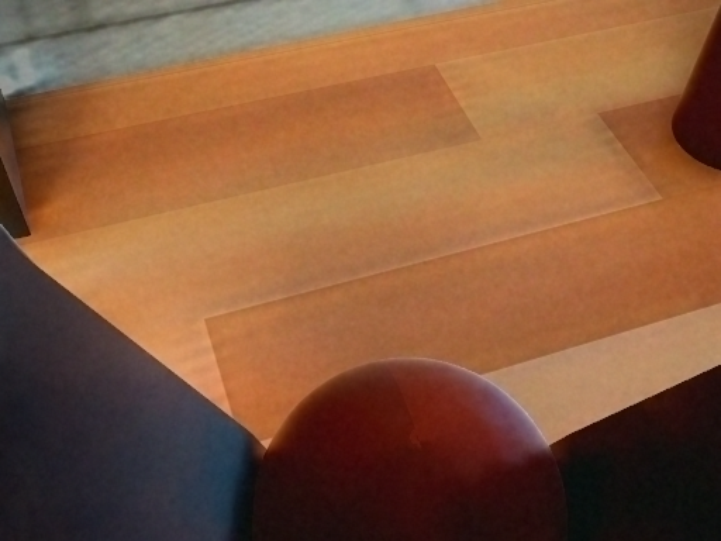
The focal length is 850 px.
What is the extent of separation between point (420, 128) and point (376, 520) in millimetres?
147

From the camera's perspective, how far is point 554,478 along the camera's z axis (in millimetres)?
78

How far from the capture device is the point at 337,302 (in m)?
0.172

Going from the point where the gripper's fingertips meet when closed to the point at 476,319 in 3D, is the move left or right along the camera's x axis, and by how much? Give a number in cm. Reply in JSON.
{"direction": "right", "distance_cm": 2.0}

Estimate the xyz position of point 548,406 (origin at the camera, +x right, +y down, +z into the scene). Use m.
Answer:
(0.035, 0.026, 0.159)

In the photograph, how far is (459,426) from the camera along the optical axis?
73 mm

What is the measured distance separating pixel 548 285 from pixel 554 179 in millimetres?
31

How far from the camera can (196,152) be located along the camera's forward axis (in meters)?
0.197

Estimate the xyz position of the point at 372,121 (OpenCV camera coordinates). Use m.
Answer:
(0.003, -0.036, 0.206)

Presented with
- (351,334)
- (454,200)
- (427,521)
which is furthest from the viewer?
(454,200)

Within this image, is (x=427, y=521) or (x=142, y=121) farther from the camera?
(x=142, y=121)

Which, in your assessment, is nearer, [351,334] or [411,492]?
[411,492]

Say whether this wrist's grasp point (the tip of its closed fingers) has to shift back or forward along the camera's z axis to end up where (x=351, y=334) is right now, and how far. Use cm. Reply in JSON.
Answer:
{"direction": "forward", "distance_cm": 6.9}

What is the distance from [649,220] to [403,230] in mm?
56

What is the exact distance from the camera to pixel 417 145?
20.1cm

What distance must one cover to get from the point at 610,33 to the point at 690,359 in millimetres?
105

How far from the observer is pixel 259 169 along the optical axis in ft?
0.638

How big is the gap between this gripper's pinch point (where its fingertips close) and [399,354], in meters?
0.067

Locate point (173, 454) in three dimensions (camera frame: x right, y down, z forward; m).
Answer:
(-0.012, 0.011, 0.052)

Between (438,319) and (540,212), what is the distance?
0.039 metres

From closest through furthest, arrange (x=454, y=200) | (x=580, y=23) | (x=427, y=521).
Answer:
1. (x=427, y=521)
2. (x=454, y=200)
3. (x=580, y=23)

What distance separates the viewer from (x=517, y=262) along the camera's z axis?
0.180 metres

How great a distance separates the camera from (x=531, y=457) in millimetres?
76

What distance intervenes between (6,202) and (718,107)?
15.5 cm

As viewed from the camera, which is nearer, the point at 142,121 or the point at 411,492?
the point at 411,492

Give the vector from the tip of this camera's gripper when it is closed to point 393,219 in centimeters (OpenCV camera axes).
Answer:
(0.3, -3.7, 8.8)

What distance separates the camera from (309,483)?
0.239 feet
